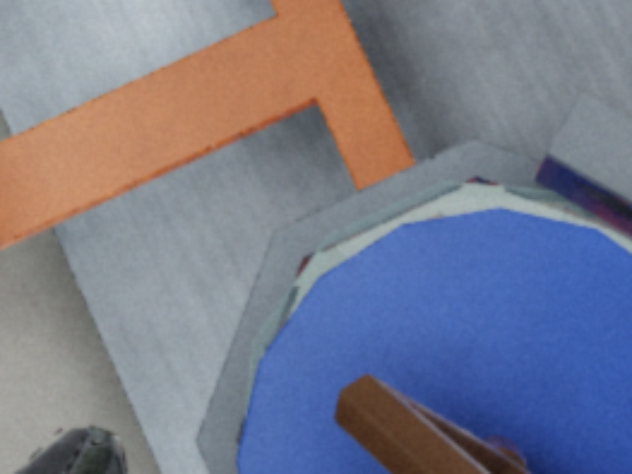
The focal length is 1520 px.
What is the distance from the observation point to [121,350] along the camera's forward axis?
9.21 inches

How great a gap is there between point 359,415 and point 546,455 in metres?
0.023

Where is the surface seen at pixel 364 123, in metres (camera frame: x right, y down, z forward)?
(0.006, -0.014, 0.192)

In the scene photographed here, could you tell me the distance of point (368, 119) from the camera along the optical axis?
0.192 meters

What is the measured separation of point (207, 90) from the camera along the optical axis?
7.67 inches

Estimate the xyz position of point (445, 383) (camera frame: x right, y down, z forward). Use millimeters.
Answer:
(9, 10, 109)

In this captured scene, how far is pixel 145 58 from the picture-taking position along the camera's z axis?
235mm

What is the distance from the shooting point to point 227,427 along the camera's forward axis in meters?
0.144

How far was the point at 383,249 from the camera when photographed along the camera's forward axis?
109 millimetres

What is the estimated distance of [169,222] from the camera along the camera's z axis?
23.4 centimetres

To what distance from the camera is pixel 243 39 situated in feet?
0.638
